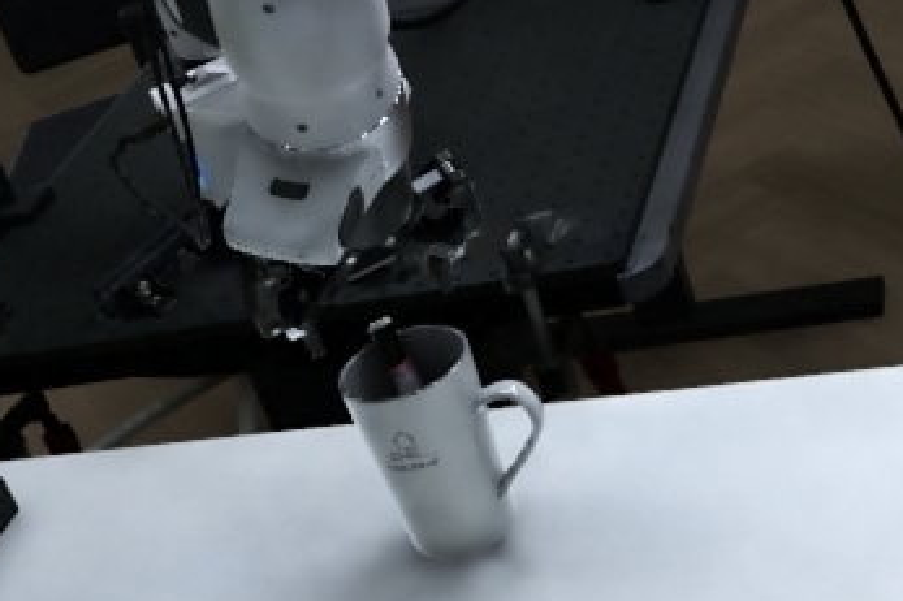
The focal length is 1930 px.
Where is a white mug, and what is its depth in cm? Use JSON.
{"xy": [438, 469], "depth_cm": 117.5}
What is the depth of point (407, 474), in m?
1.180
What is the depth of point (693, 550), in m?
1.143
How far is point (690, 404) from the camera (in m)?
1.279
